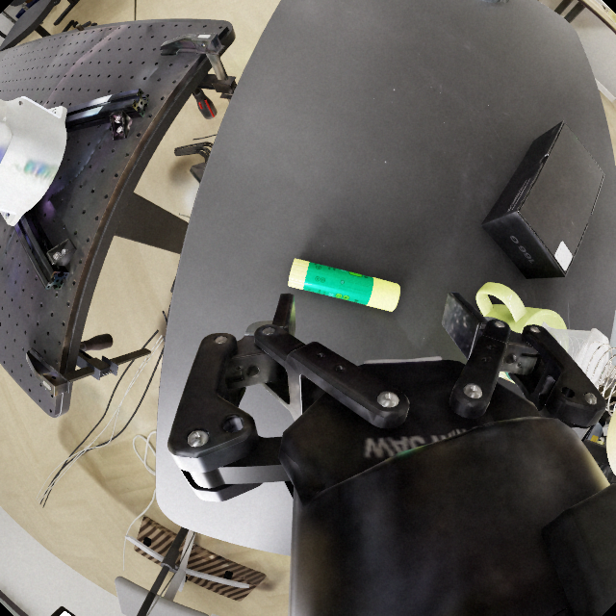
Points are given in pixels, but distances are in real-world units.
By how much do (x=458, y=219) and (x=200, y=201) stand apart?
312mm

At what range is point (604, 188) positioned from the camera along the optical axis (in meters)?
0.300

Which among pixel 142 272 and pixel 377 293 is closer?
pixel 377 293

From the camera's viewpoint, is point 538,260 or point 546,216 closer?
point 546,216

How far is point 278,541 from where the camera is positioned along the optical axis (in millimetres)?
342

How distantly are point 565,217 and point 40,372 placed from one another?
27.39 inches

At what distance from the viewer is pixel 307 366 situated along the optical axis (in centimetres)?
8.7

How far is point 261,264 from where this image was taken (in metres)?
0.322

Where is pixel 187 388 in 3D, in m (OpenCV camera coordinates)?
(-0.037, 0.025, 0.083)

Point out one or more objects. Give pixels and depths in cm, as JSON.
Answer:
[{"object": "black box", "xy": [554, 191], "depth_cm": 23.3}, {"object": "glue stick", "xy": [353, 285], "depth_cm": 29.0}]

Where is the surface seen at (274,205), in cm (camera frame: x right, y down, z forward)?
(-3.8, -11.6, 31.8)

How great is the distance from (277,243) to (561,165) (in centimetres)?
36.7

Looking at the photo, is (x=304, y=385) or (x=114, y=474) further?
(x=114, y=474)

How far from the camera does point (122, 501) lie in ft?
3.729

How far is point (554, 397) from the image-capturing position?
0.228ft

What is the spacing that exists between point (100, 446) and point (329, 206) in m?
1.575

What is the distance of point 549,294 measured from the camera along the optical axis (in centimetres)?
31.4

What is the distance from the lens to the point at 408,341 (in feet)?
1.058
